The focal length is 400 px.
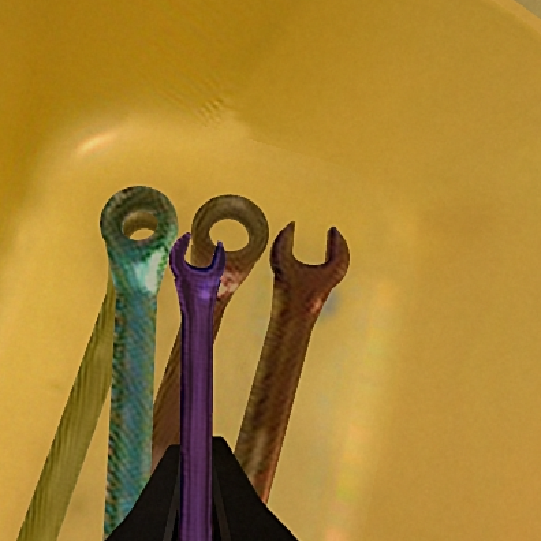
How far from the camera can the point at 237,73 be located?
12.9cm

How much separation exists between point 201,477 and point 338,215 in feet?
0.33

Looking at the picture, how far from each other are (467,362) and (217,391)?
73 millimetres

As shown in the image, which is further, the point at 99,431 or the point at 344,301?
the point at 344,301

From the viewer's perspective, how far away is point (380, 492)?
12.8 cm

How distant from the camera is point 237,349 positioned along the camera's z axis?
137 mm

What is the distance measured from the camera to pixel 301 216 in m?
0.15

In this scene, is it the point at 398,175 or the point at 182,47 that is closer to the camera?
the point at 182,47

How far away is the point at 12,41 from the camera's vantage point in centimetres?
10.3

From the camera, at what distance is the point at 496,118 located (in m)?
0.12

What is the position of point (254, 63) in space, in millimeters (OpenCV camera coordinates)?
(-6, -61, 125)

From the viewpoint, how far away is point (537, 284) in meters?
0.11

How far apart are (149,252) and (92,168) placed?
4.6 cm

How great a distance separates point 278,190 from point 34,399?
112 millimetres

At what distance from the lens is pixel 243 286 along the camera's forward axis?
143mm

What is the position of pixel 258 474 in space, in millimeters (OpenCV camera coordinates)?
(-4, 64, 123)

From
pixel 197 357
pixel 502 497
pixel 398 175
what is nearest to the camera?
pixel 502 497
